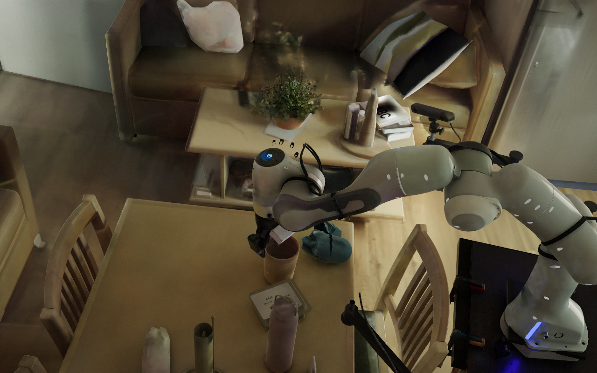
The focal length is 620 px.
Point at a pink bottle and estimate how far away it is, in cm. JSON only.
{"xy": [274, 359], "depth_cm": 158.5}
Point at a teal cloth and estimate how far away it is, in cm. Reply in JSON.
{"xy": [339, 248], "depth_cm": 188.1}
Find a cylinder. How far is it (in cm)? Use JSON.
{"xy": [202, 345], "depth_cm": 138.1}
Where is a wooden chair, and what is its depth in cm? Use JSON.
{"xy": [55, 294], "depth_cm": 164.1}
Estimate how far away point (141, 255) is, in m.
1.885
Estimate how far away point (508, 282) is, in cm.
181.1
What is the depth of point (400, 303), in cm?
203.3
